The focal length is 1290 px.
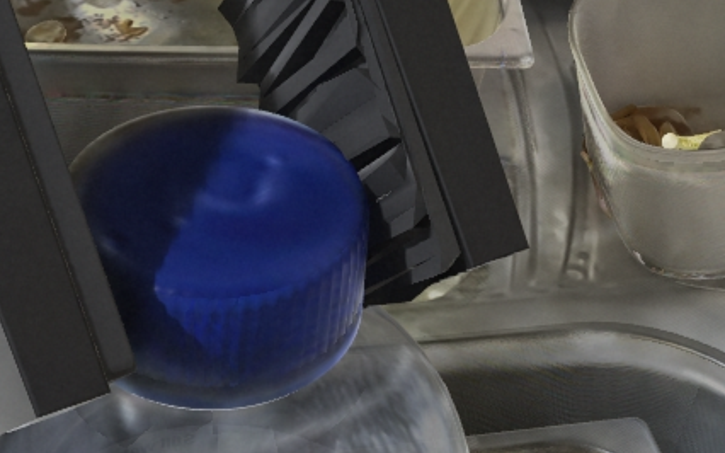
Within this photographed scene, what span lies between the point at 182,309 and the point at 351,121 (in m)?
0.027

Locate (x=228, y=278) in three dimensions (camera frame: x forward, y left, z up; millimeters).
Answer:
(113, 12, -5)

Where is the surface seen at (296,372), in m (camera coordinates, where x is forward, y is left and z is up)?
(0.121, 0.006, -0.014)

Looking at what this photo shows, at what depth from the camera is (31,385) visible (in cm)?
10.2

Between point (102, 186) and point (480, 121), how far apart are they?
3.6 cm

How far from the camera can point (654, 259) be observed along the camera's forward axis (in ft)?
2.198

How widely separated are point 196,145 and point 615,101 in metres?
0.668

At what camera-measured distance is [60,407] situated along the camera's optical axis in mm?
102

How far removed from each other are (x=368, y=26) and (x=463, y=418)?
0.561 metres

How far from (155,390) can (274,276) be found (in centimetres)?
1.7

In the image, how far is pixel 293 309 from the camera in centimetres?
11.5

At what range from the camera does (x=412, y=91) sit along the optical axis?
120 mm

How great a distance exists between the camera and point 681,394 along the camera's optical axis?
65.9 cm

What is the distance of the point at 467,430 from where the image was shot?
67.2 cm

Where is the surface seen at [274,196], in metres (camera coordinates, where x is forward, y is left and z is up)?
(0.122, 0.008, 0.003)

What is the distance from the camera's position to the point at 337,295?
11.9 centimetres

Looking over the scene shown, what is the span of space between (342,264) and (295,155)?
1.5cm

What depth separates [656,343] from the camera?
0.650 metres
